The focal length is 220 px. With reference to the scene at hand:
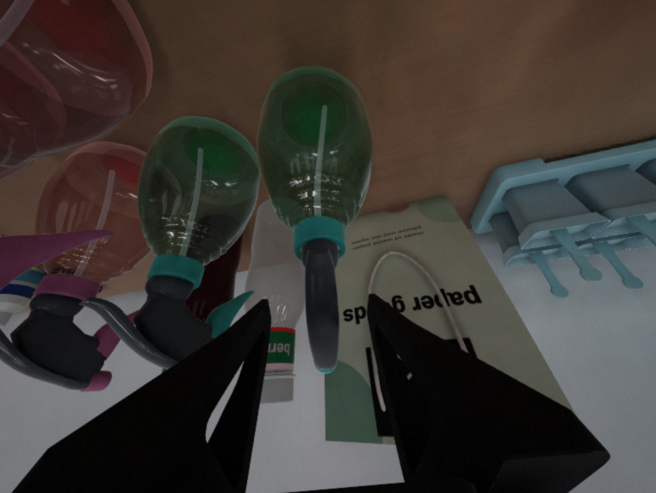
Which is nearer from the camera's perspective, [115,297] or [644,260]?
[644,260]

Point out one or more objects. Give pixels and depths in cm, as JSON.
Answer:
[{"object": "green spray bottle", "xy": [324, 167], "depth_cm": 12.2}, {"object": "light blue popsicle mold", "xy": [612, 158], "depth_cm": 22.5}]

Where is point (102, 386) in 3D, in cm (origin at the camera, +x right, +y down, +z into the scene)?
(-16.9, 10.5, 16.8)

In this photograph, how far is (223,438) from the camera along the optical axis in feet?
0.255

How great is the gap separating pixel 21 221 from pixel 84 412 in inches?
13.56

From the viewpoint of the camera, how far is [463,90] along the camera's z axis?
0.605 ft

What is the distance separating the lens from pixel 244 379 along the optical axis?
8.9 centimetres

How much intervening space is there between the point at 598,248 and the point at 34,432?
2.982 feet

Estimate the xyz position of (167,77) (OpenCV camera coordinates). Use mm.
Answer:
(-118, -125, 166)

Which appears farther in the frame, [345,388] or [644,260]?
[644,260]

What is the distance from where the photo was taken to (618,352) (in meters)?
0.250

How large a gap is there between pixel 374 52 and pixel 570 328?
37.0 cm

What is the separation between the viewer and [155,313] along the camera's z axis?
129 millimetres

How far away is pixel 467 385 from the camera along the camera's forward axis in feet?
0.159

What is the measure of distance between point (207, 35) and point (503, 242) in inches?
13.79

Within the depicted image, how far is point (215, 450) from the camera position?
76 millimetres

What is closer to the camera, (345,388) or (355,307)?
(345,388)

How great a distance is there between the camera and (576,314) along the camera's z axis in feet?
0.909
